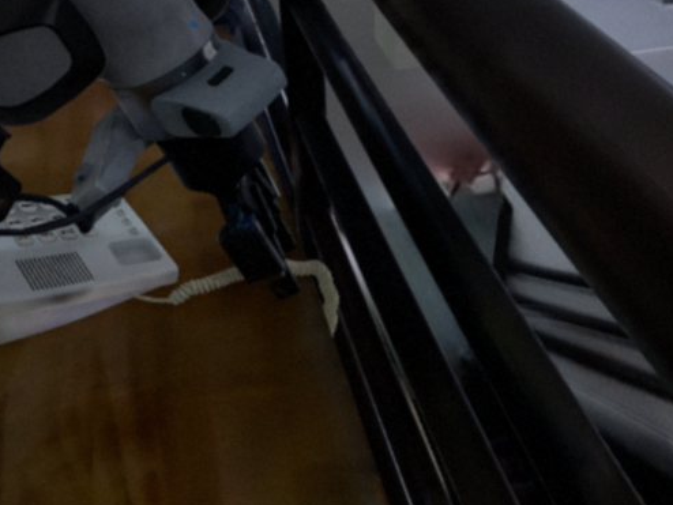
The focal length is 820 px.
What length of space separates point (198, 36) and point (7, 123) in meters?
0.144

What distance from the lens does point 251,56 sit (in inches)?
22.81

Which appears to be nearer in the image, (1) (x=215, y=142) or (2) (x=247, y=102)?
(2) (x=247, y=102)

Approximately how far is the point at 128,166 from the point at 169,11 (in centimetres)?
12.1

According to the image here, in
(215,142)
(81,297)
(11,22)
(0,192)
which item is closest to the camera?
(0,192)

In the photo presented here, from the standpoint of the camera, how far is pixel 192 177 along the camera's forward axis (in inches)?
24.58

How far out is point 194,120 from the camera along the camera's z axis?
0.567m

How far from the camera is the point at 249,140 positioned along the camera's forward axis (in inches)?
24.65

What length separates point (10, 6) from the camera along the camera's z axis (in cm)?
51.7

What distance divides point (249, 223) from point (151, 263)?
13.8cm

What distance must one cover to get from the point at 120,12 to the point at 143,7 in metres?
0.015

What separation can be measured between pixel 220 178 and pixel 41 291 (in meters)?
0.171

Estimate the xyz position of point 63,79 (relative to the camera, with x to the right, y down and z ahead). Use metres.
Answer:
(-0.180, -0.114, 0.539)

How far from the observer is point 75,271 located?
2.230 feet

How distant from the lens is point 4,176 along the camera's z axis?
1.192ft

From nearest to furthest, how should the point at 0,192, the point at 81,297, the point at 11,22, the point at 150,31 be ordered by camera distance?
the point at 0,192
the point at 11,22
the point at 150,31
the point at 81,297

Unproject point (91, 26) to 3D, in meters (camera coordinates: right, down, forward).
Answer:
(-0.161, -0.149, 0.538)

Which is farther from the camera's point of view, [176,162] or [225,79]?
[176,162]

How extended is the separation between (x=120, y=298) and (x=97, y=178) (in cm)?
15.6

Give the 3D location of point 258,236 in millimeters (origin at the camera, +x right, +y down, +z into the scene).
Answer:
(-59, -12, 619)

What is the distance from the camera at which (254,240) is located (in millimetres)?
620

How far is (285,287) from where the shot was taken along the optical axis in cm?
69.3

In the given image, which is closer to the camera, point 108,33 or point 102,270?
point 108,33
